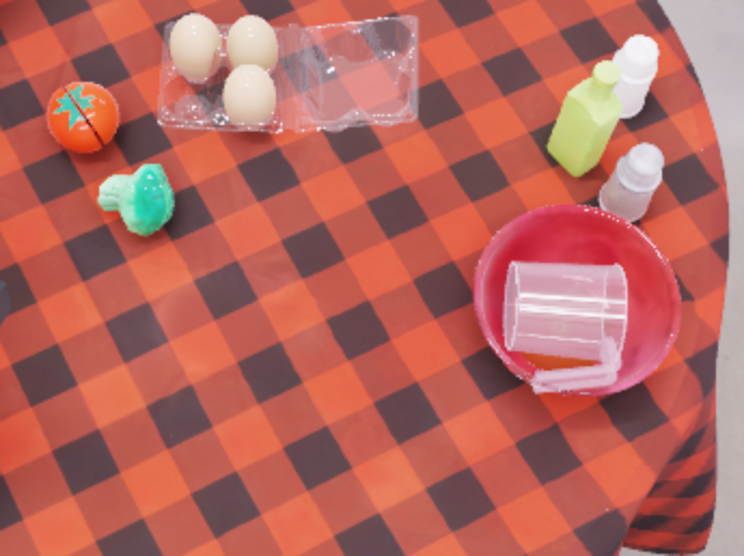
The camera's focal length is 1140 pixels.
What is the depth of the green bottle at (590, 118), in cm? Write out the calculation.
Actual span ≈ 4.6 cm
Edges: (562, 105), (613, 129)
Span in pixels = √((613 - 562)² + (129 - 105)²) = 56 px
Distance = focal length × actual span / span in pixels = 1140 × 4.6 / 56 = 93.6 cm
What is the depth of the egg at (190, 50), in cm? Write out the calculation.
Actual span ≈ 4.9 cm
Edges: (182, 70), (206, 17)
Span in pixels = √((206 - 182)² + (70 - 17)²) = 58 px
Distance = focal length × actual span / span in pixels = 1140 × 4.9 / 58 = 96.3 cm
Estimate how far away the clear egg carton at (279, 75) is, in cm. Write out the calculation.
Actual span ≈ 21.8 cm
Edges: (160, 79), (418, 72)
Span in pixels = √((418 - 160)² + (79 - 72)²) = 258 px
Distance = focal length × actual span / span in pixels = 1140 × 21.8 / 258 = 96.3 cm
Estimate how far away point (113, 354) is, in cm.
91.7
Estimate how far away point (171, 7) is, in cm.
102.5
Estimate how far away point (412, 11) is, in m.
1.03
